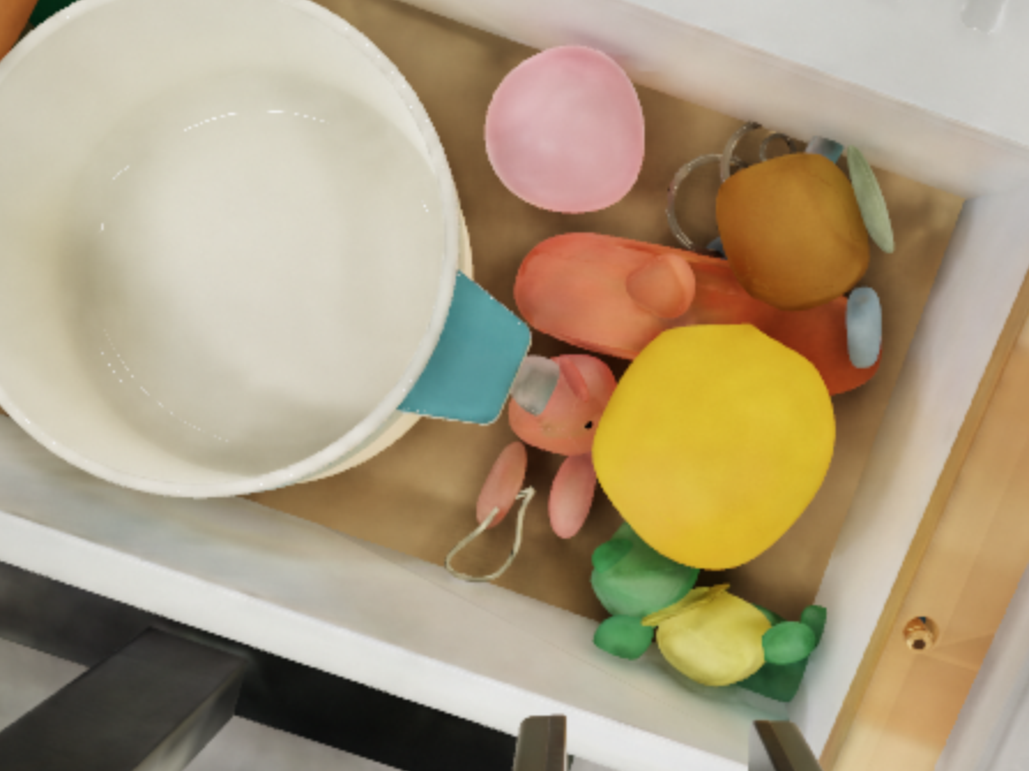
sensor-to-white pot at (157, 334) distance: 306 mm
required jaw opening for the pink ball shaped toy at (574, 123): 41 mm
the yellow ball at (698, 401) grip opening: 58 mm
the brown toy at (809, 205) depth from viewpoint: 265 mm
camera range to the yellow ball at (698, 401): 255 mm
